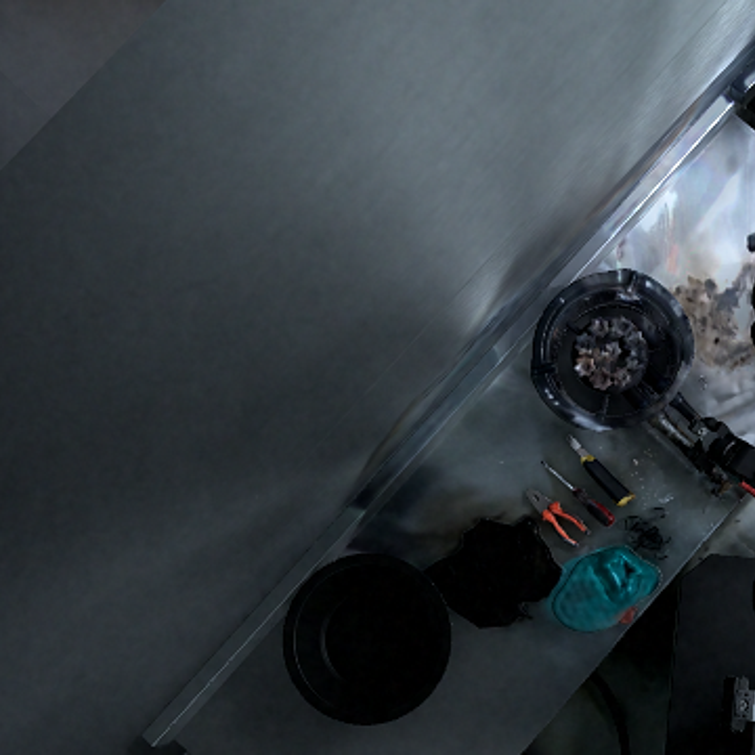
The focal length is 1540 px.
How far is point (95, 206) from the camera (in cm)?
145.1
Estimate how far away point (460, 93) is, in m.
2.043
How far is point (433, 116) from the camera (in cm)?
202.1
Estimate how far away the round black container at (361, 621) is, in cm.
317.0
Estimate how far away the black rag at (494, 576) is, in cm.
326.7
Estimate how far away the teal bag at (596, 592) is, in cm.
330.6
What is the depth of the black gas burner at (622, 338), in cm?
326.2
